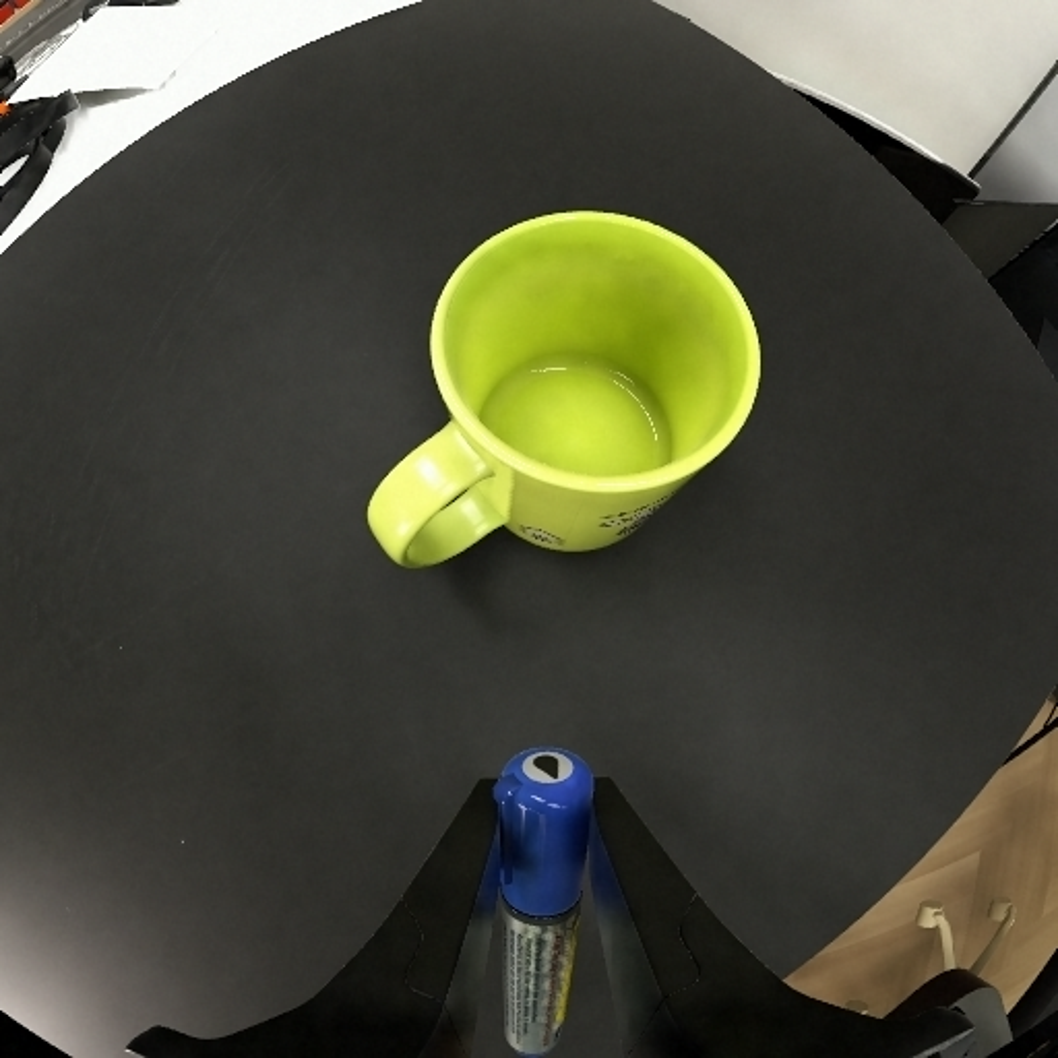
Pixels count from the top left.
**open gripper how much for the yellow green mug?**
7.2cm

